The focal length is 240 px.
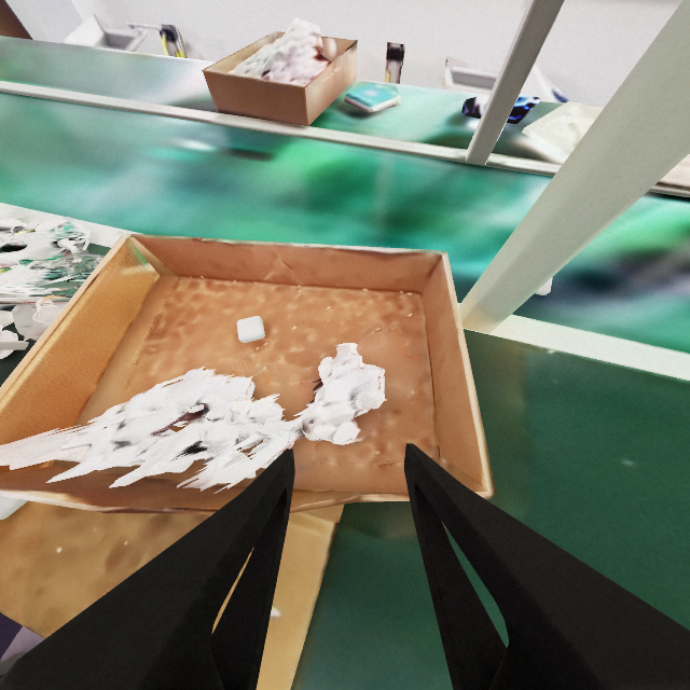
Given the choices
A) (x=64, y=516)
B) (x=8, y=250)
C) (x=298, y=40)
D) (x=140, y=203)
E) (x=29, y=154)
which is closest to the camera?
(x=64, y=516)

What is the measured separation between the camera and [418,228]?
1.328 ft

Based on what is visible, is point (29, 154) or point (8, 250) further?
point (29, 154)

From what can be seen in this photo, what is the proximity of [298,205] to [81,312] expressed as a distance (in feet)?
1.116

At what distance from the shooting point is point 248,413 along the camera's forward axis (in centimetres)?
21.6

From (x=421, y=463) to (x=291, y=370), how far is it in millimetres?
214

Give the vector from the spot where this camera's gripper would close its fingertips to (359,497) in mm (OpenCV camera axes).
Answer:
(9, 60, 67)

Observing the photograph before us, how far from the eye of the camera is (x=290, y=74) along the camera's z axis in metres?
0.559

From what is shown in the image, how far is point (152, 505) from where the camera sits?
0.551 feet

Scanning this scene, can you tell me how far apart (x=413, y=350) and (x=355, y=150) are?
0.493m

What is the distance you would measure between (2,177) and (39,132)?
0.185 metres

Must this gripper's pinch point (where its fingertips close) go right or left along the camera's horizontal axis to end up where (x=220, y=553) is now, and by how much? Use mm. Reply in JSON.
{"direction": "left", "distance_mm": 27}

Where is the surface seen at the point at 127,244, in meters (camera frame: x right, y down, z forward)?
(-0.260, -0.120, 0.285)

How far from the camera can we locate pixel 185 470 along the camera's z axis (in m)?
0.228

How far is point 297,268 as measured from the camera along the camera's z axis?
0.310m

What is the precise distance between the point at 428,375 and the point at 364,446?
0.108 m

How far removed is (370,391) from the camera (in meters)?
0.239

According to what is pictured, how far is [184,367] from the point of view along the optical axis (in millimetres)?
277

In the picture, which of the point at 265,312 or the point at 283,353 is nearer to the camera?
the point at 283,353

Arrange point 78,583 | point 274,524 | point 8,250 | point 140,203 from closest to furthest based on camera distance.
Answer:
1. point 274,524
2. point 78,583
3. point 8,250
4. point 140,203

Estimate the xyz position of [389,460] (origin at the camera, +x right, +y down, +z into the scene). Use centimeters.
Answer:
(4.4, 11.4, 23.5)

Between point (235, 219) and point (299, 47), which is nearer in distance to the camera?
point (235, 219)

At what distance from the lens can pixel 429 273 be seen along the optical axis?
30.3cm

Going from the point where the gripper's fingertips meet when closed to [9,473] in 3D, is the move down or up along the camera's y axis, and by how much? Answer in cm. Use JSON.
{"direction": "down", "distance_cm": 5.5}

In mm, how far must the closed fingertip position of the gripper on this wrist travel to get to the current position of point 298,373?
181

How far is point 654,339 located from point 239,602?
1.645ft

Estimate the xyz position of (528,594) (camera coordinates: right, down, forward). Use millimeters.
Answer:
(29, 39, 38)
